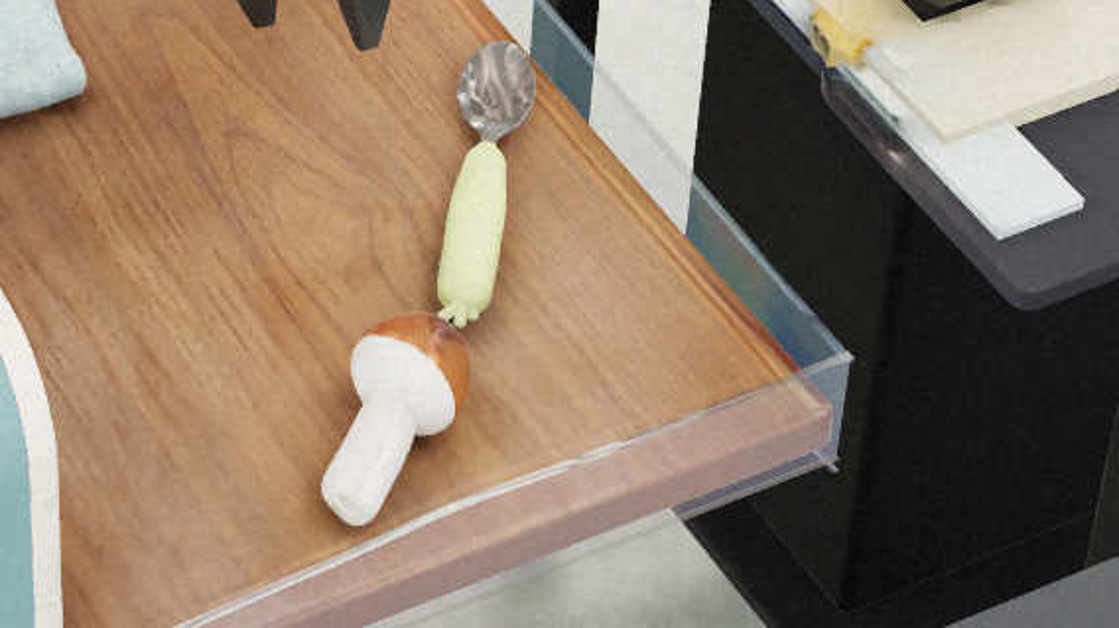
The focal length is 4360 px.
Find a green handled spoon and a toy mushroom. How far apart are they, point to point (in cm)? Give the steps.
Green handled spoon: pixel (467, 260), depth: about 160.4 cm
Toy mushroom: pixel (424, 388), depth: about 152.9 cm
Offset across the image: about 4.5 cm
Depth offset = 160.4 - 152.9 = 7.5 cm
Straight-line distance = sqrt(offset across the image^2 + depth offset^2) = sqrt(4.5^2 + 7.5^2) = 8.7 cm
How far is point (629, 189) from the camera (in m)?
1.659
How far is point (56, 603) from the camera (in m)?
1.419
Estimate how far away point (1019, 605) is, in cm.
143.8
